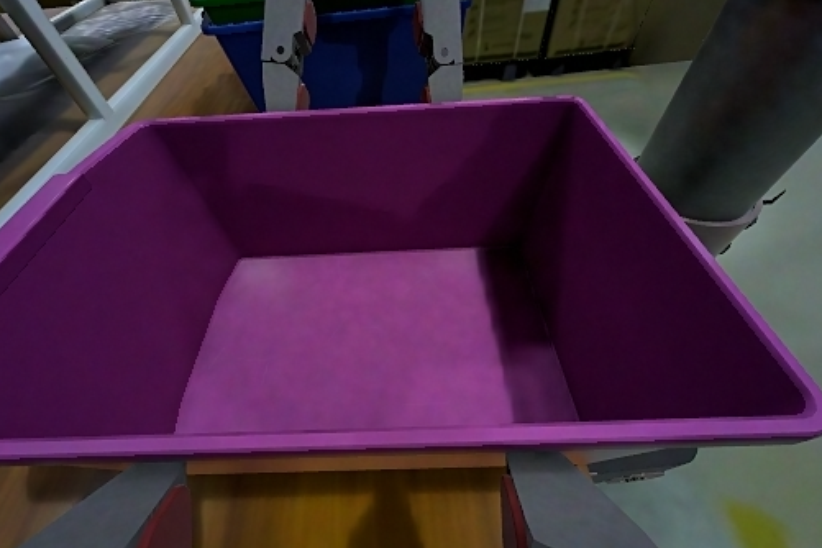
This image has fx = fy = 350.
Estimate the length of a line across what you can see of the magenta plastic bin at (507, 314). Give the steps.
Physical size ≈ 22.5 cm
Edge pixels: (338, 108), (349, 470)
Apparent size = sqrt((349 - 338)^2 + (470 - 108)^2) = 362 px
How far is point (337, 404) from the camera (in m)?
0.247
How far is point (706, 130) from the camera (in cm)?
36.3
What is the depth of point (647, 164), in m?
0.440
